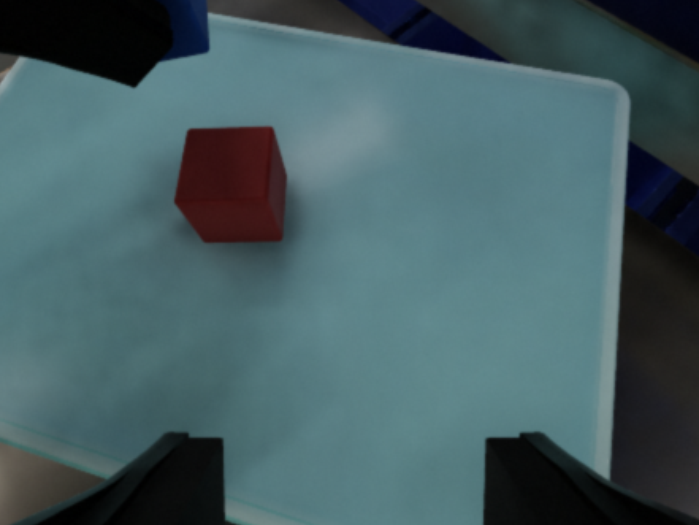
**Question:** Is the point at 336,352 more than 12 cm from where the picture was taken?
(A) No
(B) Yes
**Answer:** (B)

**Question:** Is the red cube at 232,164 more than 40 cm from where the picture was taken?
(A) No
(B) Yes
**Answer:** (A)

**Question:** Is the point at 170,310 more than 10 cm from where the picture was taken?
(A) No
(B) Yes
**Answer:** (B)

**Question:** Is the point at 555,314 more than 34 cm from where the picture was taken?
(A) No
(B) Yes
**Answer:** (A)

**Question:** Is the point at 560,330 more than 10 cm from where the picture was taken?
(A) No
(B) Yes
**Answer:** (B)

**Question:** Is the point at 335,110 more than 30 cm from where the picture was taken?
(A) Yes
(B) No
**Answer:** (B)

